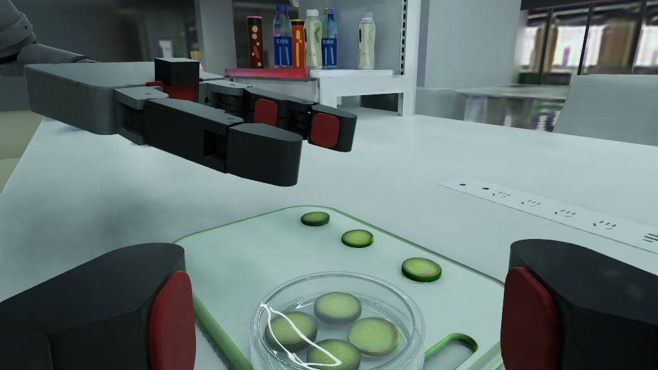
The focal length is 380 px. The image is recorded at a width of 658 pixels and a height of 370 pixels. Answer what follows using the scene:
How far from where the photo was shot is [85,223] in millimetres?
446

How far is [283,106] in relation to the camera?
16.28 inches

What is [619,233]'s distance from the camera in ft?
1.317

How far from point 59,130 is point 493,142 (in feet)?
3.958

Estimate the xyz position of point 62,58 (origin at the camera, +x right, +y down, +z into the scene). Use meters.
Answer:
(-0.314, -0.150, 0.444)

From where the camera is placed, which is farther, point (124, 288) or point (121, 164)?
point (121, 164)

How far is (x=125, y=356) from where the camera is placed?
8.3cm

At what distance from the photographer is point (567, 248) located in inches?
4.65

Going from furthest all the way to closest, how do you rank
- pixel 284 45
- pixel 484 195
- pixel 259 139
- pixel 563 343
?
pixel 284 45, pixel 484 195, pixel 259 139, pixel 563 343

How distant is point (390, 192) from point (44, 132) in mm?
1082

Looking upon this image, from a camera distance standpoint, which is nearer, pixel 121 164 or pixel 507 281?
pixel 507 281

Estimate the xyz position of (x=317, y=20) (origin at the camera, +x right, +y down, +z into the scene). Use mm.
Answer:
(-35, -509, 1162)

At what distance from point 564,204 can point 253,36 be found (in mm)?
1403

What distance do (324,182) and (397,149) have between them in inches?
11.05

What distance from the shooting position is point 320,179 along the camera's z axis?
0.608 m

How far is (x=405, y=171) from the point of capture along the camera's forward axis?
25.44 inches

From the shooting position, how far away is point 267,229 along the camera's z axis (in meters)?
0.409
